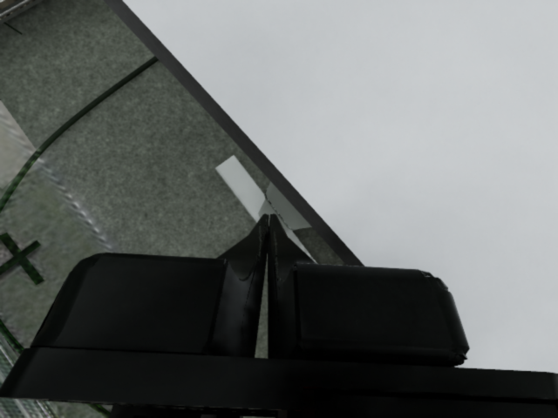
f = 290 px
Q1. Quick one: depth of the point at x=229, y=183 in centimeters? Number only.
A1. 72.5

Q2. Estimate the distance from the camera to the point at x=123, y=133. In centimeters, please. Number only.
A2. 73.9

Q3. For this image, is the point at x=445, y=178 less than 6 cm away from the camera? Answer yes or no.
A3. No.

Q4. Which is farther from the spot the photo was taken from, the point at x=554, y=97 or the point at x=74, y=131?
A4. point at x=74, y=131

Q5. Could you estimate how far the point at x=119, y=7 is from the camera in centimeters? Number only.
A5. 9.9

